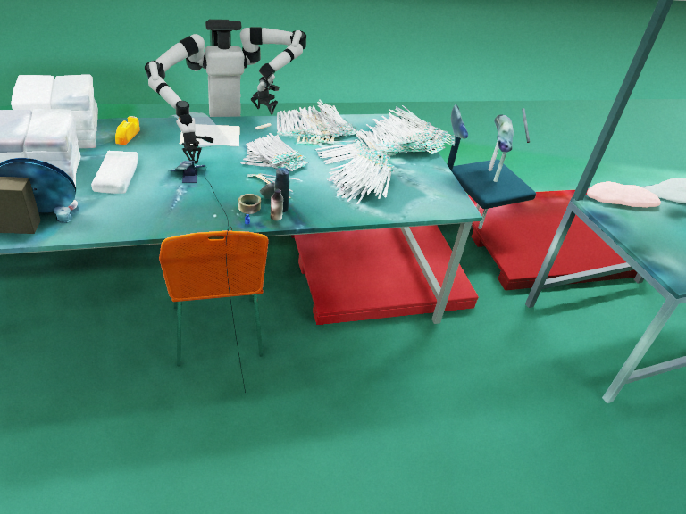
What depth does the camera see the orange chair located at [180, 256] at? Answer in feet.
I'd estimate 8.0 ft.
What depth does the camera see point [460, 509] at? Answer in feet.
I'd estimate 8.4 ft.
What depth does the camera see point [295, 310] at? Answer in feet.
I'd estimate 10.9 ft.
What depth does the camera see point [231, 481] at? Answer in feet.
I'd estimate 8.3 ft.
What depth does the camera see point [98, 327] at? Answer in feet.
I'd estimate 10.1 ft.
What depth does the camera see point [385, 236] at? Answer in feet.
I'd estimate 12.4 ft.
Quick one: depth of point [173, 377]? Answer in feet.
Maybe 9.5 ft.
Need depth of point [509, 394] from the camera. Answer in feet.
About 10.0 ft.
